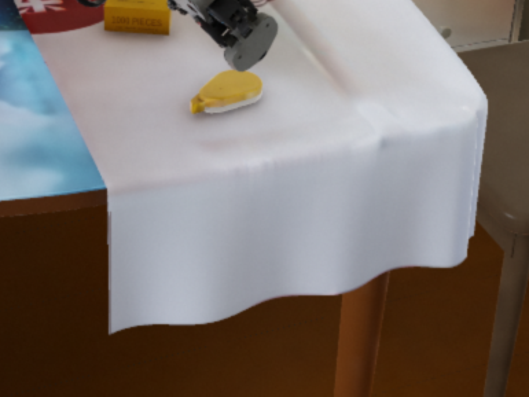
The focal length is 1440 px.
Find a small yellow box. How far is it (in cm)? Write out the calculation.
Pixel: (136, 8)
Edge pixels: (104, 12), (171, 17)
Apparent span = sqrt((171 - 104)^2 + (17 - 12)^2) = 67 px
Actual span ≈ 6.9 cm
Distance = focal length * actual span / apparent span = 1440 * 6.9 / 67 = 148.3 cm
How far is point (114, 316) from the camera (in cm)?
133.9
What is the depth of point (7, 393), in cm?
207.5
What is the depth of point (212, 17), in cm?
133.3
